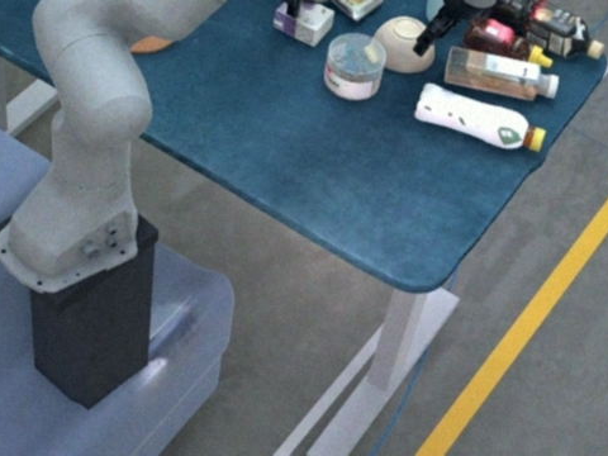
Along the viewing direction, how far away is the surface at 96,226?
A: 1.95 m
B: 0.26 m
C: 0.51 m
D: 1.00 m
A
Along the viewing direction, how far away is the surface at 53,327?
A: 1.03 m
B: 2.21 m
B
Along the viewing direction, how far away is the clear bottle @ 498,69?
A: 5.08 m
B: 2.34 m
B
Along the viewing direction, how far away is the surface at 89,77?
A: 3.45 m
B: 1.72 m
B
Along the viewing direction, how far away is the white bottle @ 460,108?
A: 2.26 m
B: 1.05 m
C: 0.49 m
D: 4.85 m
A
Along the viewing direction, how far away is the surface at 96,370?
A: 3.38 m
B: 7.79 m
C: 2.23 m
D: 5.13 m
C
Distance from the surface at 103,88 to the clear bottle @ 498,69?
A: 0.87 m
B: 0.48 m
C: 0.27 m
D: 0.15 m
A
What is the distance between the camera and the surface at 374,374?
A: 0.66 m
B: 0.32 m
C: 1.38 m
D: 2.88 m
D
